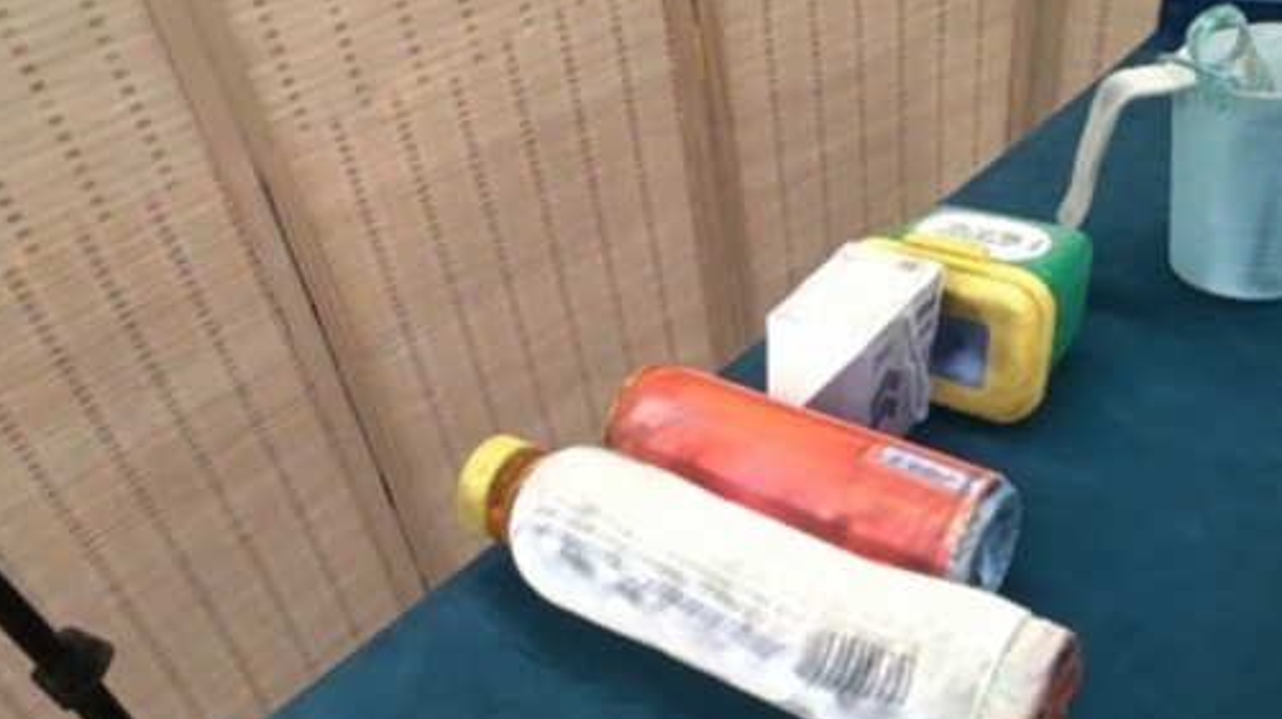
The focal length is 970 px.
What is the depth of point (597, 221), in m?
1.11
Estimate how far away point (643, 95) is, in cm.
107.4
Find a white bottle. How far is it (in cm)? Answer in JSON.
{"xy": [758, 612], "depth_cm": 30.1}
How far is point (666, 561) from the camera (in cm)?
32.3
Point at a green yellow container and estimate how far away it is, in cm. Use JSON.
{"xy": [1017, 323], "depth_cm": 38.4}
